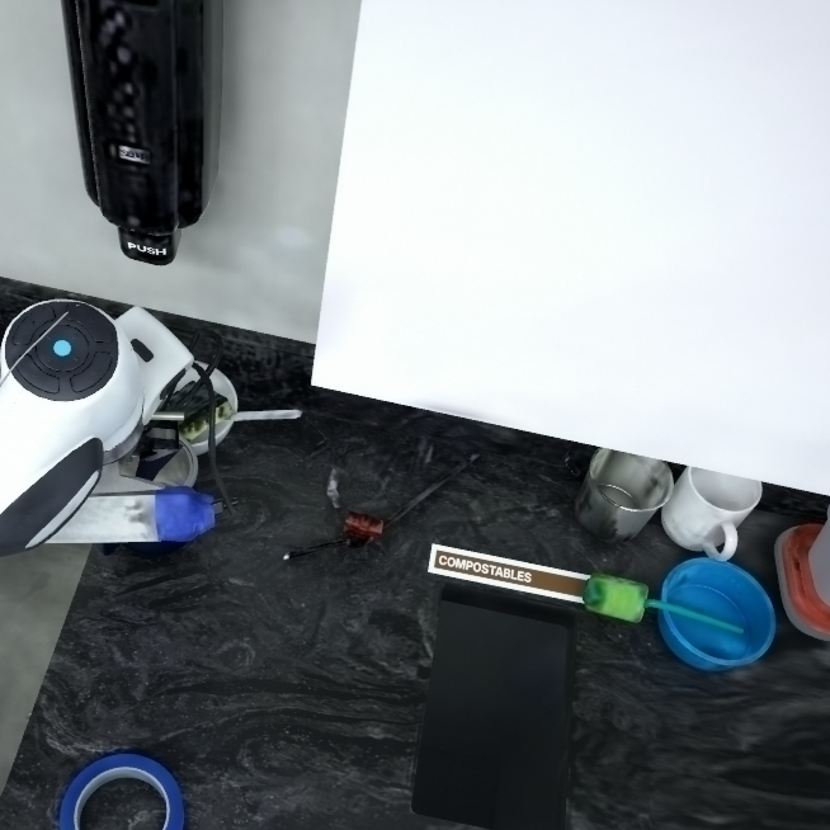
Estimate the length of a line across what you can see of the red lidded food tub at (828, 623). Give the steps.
Actual size ≈ 12.5 cm
Opposite edges: (791, 527), (825, 640)
Apparent size = √((825 − 791)² + (640 − 527)²) = 118 px
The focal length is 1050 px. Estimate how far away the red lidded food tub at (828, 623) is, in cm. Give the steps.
Depth = focal length × actual size / apparent size = 1050 × 12.5 / 118 = 111.2 cm
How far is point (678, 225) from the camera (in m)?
0.49
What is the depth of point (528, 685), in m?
1.53
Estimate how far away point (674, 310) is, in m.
0.54
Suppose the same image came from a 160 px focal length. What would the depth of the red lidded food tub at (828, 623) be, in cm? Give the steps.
Depth = focal length × actual size / apparent size = 160 × 12.5 / 118 = 16.9 cm
